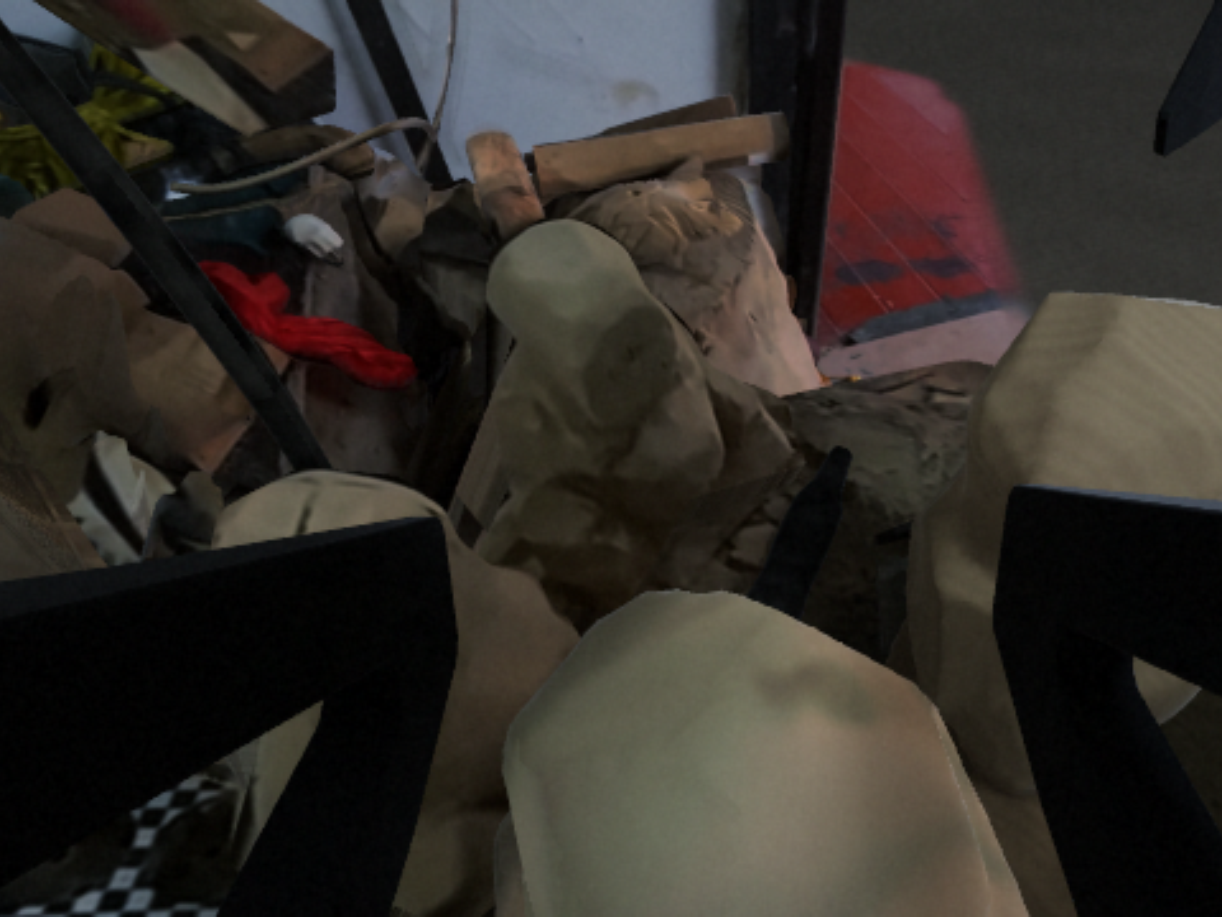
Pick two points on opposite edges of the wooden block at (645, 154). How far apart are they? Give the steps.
Actual size ≈ 22.2 cm
Edge pixels: (537, 170), (789, 134)
Size in pixels = √((789 − 537)² + (170 − 134)²) = 255 px
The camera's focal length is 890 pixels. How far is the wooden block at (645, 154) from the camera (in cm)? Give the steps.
Depth = focal length × actual size ÷ size in pixels = 890 × 22.2 ÷ 255 = 77.5 cm
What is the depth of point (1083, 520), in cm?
6.2
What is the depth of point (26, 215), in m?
0.552
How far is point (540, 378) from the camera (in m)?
0.324
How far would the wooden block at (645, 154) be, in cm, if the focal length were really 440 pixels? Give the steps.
Depth = focal length × actual size ÷ size in pixels = 440 × 22.2 ÷ 255 = 38.3 cm
